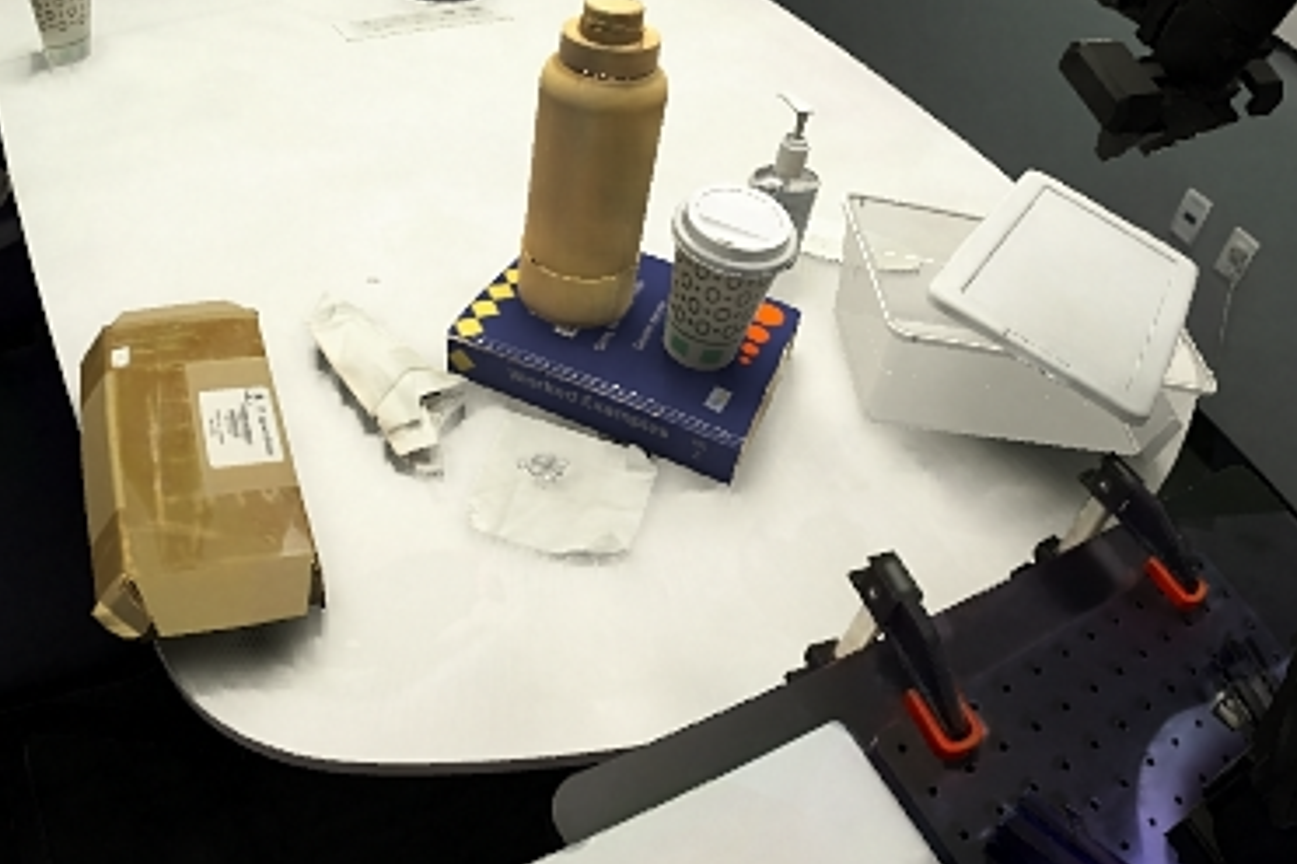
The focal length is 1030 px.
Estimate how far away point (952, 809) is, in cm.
44.3
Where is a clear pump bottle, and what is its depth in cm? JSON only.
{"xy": [798, 190], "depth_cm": 86.4}
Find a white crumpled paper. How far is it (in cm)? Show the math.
Pixel: (596, 498)
Endpoints: (480, 468), (642, 513)
Size in pixels = √((642 − 480)² + (513 − 468)²) = 168 px
Physical size ≈ 12.2 cm
Depth = focal length × physical size ÷ size in pixels = 1030 × 12.2 ÷ 168 = 74.8 cm
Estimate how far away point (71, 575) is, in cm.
89.0
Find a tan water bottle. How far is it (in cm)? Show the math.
Pixel: (610, 180)
Endpoints: (528, 184), (649, 200)
Size in pixels = √((649 − 528)² + (200 − 184)²) = 122 px
Physical size ≈ 8.8 cm
Depth = focal length × physical size ÷ size in pixels = 1030 × 8.8 ÷ 122 = 74.3 cm
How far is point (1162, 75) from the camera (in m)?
0.519
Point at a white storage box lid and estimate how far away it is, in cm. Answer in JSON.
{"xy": [1005, 285], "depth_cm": 77.5}
